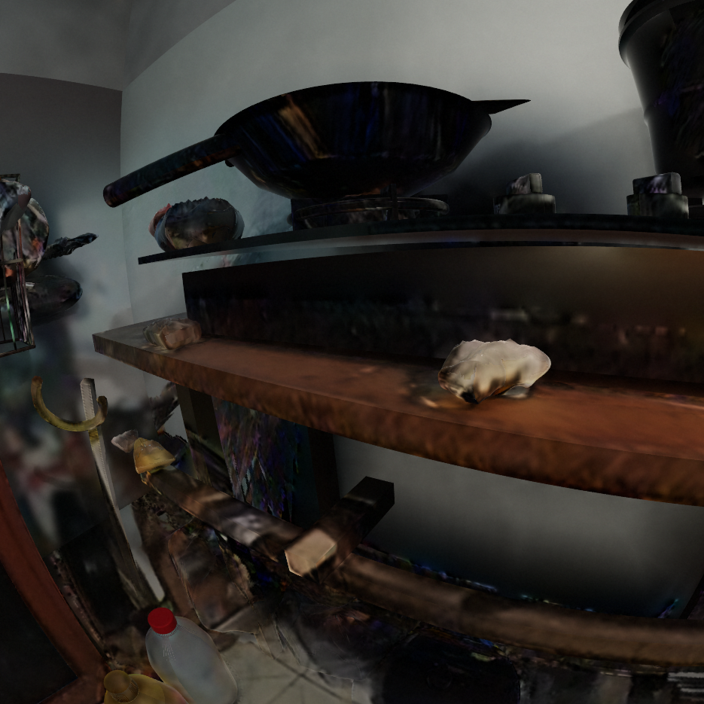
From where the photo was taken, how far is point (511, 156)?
49.2cm

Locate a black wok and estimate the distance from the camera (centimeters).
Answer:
(369, 153), 32.9 centimeters

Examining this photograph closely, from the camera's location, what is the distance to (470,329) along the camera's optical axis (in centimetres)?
22.2

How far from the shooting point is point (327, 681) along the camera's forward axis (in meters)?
0.60

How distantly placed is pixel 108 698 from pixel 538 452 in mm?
673

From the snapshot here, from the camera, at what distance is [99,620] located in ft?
2.22

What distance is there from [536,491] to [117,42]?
1809mm

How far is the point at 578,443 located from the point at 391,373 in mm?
124

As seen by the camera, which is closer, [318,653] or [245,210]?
[318,653]

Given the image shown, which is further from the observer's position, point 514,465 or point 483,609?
point 483,609

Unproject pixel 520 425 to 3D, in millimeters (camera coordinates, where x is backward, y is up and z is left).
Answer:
(-161, -33, -74)

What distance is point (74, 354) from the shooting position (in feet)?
3.31

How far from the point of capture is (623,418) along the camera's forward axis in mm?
153

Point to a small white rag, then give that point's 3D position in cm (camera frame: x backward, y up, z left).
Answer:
(517, 365), at (-18.0, -0.7, -8.1)

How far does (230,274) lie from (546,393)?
0.861 feet

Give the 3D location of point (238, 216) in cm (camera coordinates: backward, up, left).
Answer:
(-55.3, 20.4, 17.3)

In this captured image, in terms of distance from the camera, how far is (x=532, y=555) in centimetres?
62.6

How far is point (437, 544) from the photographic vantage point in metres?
0.74

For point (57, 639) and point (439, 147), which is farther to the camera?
point (57, 639)
